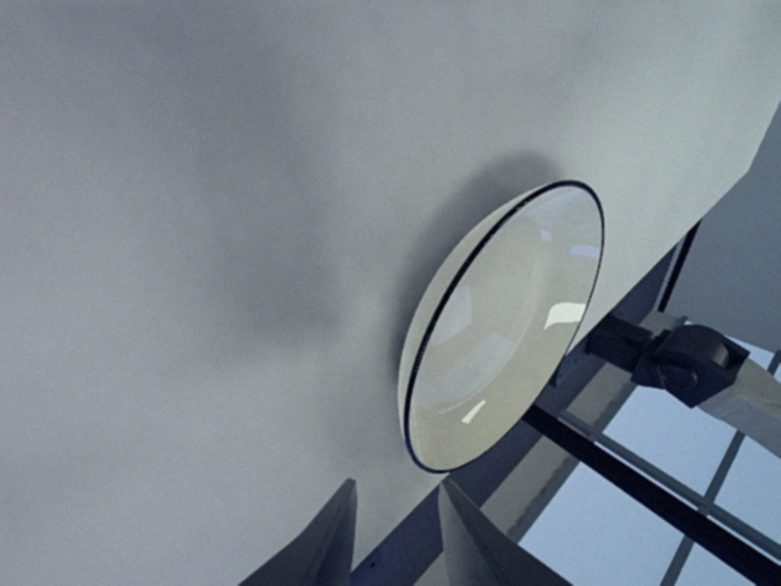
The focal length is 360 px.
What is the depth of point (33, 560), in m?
0.11
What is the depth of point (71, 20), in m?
0.07
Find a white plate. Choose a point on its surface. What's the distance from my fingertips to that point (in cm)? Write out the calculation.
Where the fingertips would meet: at (398, 488), depth ~ 10.7 cm
White plate: at (511, 300), depth ~ 23.3 cm
Forward = object depth - fingertip depth = 23.3 - 10.7 = 12.6 cm
Right of the fingertips ~ 7.7 cm
Down from the fingertips ~ -5.3 cm
Total distance = sqrt(forward**2 + right**2 + down**2) = sqrt(12.6**2 + 7.7**2 + (-5.3)**2) = 15.7 cm
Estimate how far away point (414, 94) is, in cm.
13.4
